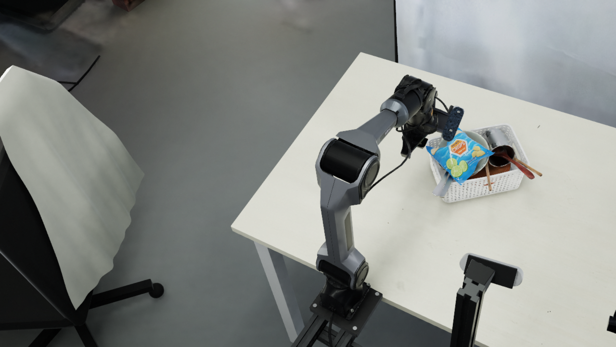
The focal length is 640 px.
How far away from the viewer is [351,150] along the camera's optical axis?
108.9 cm

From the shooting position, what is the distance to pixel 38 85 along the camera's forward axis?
164.8 centimetres

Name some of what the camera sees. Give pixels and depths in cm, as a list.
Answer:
- reddish brown wooden spoon [498, 150]: 158.6 cm

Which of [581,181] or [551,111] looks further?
[551,111]

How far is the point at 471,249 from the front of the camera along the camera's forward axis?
4.833 feet

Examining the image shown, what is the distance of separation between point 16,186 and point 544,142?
1.323 m

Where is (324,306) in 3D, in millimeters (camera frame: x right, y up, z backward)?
(35, -288, -1382)

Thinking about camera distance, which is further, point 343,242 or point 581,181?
point 581,181

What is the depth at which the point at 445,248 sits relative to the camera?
4.868 feet

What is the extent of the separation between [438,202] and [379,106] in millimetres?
359

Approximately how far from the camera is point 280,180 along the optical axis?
166.7 cm

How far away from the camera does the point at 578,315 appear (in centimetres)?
134.6

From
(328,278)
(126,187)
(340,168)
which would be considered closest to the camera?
(340,168)

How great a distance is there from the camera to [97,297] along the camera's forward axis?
226.6 cm

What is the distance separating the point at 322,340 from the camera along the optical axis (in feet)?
4.695

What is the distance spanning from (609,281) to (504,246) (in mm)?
230

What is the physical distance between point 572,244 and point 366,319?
1.658ft

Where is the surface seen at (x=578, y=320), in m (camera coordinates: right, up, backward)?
(0.569, -0.310, -1.339)
